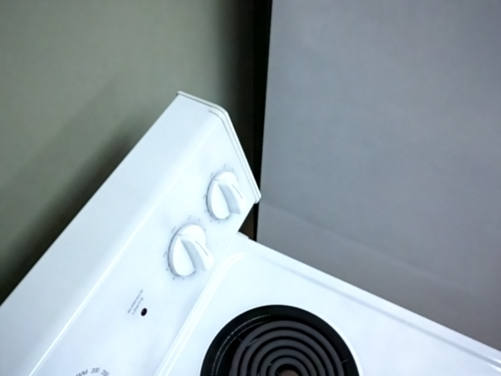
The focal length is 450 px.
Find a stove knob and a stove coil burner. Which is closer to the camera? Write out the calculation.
Stove knob: pixel (189, 254), depth ≈ 42.1 cm
Stove coil burner: pixel (321, 338), depth ≈ 55.9 cm
Compare the depths: 42.1 < 55.9
Answer: stove knob
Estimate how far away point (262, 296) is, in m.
0.599
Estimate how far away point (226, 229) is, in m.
0.495
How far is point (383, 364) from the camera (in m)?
0.554
